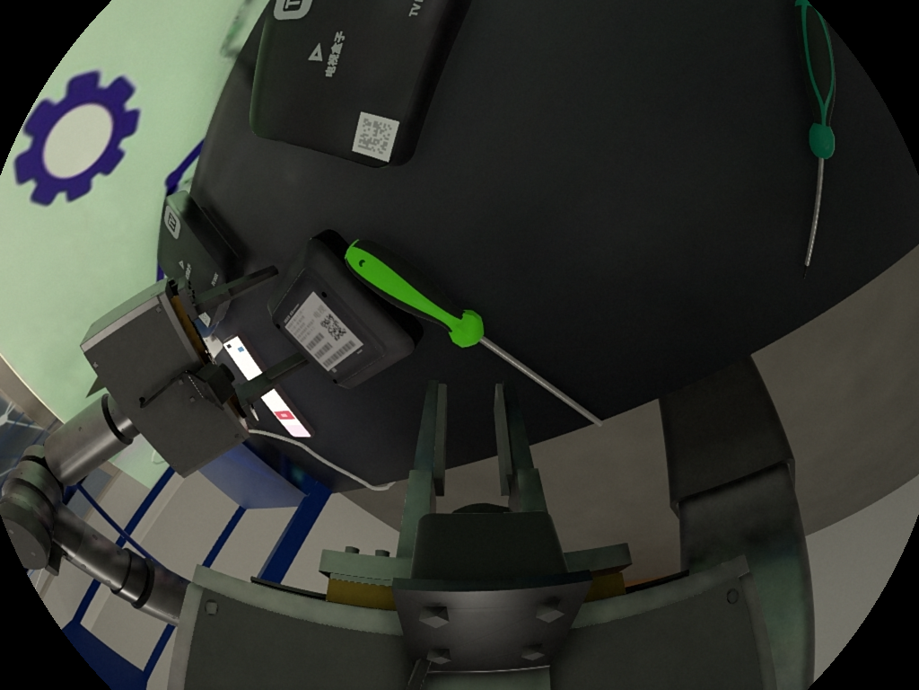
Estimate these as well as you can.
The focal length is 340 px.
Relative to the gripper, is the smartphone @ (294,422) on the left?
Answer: Yes.
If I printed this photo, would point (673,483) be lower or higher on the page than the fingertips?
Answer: Lower.
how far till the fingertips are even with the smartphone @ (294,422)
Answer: About 158 mm.
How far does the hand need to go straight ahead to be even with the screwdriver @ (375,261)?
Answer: About 90 mm.
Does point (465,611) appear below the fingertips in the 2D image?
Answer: Yes.
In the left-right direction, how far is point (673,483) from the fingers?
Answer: Right 247 mm.
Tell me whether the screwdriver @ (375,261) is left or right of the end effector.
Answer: Left.
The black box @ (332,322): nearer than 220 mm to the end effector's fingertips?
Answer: Yes.
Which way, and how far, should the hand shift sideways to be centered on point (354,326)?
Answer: Left 77 mm.
